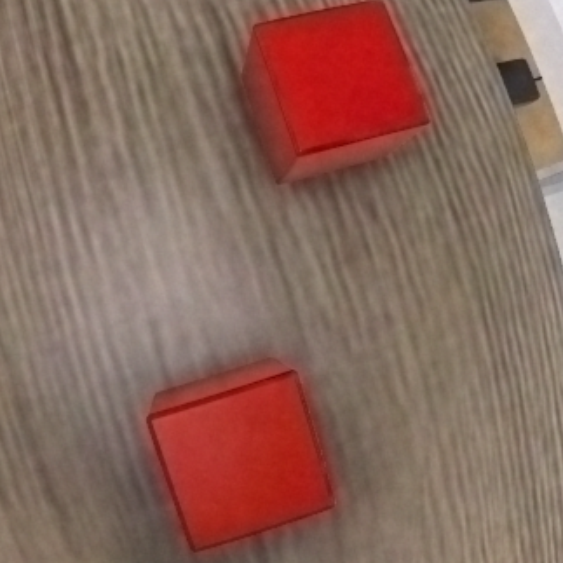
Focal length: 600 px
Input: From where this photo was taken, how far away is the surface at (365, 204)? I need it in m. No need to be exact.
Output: 0.14 m
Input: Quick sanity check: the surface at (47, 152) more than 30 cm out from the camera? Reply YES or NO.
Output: NO
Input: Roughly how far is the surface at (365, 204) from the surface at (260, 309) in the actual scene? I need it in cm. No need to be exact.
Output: 4 cm
